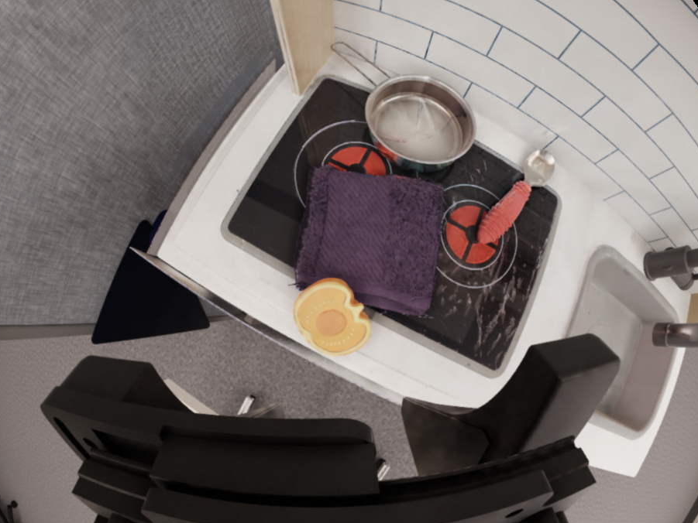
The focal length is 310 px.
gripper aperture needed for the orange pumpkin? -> Roughly 4.6 cm
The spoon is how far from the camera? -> Roughly 25.0 cm
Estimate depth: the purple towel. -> Roughly 23.4 cm
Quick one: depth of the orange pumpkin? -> Roughly 21.1 cm
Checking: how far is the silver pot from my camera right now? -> Roughly 26.0 cm
